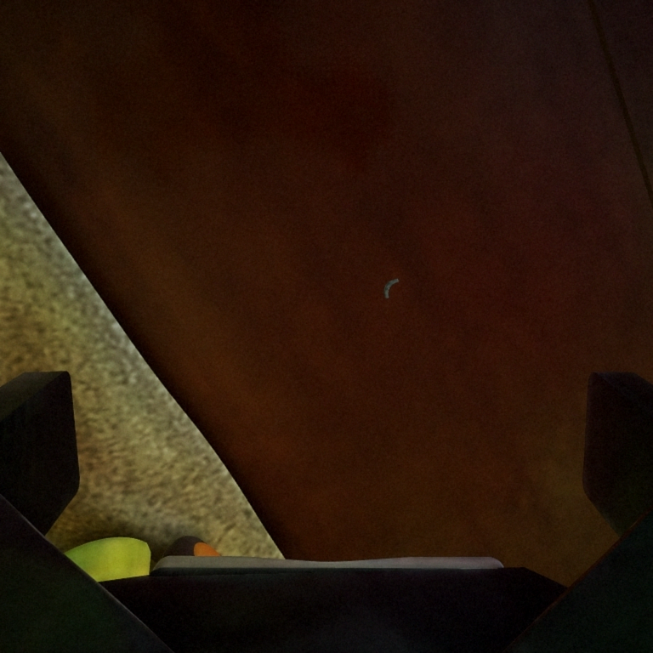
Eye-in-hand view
<question>What's the distance to pixel (346,481) from the camera position? Answer in a sentence.</question>
<answer>The camera is 276 millimeters from pixel (346,481).</answer>
<question>How far is pixel (137,62) from me, looking through this camera? Tell me briefly.</question>
<answer>About 211 millimeters.</answer>
<question>I need to know: is pixel (247,566) over 97 millimeters from the camera?</question>
<answer>no</answer>
<question>From the camera's point of view, is pixel (384,544) or pixel (617,218) farther away? Answer in a sentence.</question>
<answer>Pixel (384,544) sits farther back.</answer>
<question>Tell me the distance between pixel (384,544) and pixel (617,218). Answer in a sentence.</question>
<answer>I get 147 millimeters.</answer>
<question>Please verify whether the lens is less than 490 millimeters from pixel (179,170).</question>
<answer>yes</answer>
<question>Kindly provide the distance between pixel (247,566) and pixel (137,62). Answer in a sentence.</question>
<answer>The distance is about 183 millimeters.</answer>
<question>how far apart pixel (346,481) and pixel (179,170)
Tell me briefly.</question>
<answer>approx 127 millimeters</answer>
